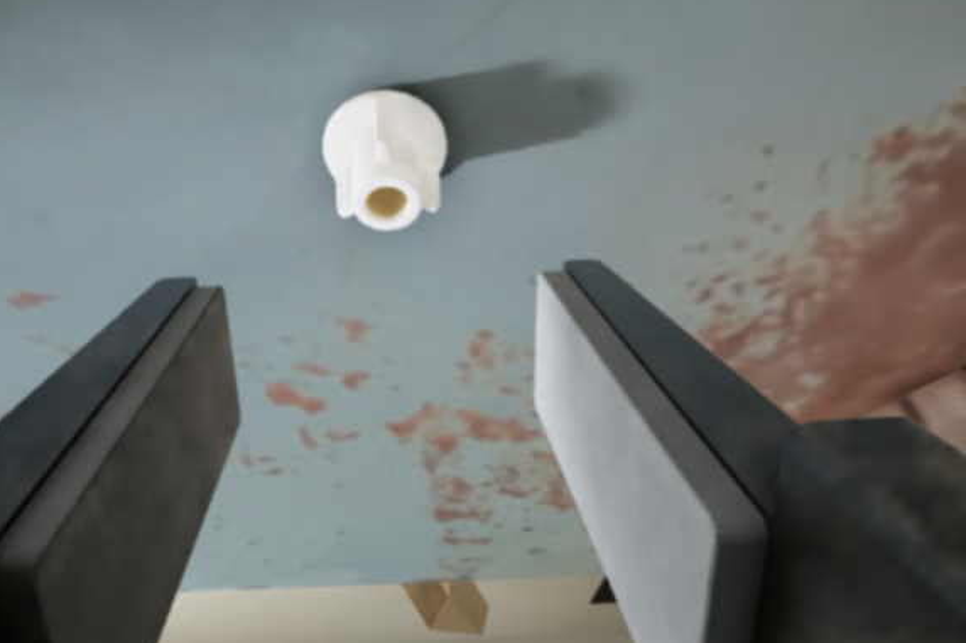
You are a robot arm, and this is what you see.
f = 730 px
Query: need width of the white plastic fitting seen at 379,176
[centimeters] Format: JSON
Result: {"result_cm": 2}
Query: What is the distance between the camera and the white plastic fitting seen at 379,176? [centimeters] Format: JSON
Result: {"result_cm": 13}
